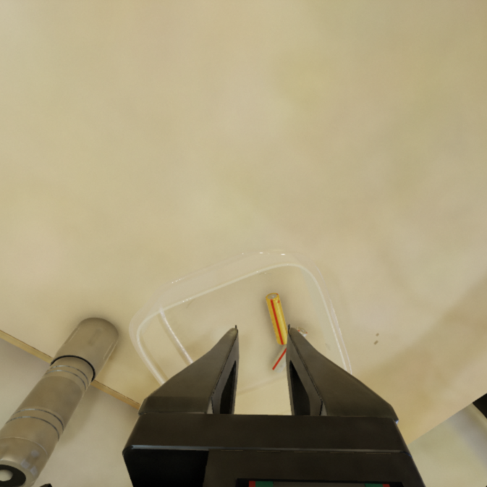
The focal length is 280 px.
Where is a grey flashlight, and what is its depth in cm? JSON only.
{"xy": [74, 366], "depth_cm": 17.4}
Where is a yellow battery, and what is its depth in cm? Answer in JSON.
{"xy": [279, 320], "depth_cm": 21.8}
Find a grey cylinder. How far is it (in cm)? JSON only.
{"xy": [22, 460], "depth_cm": 12.4}
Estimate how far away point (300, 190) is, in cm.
19.3
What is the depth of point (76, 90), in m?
0.157
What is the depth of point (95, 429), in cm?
21.7
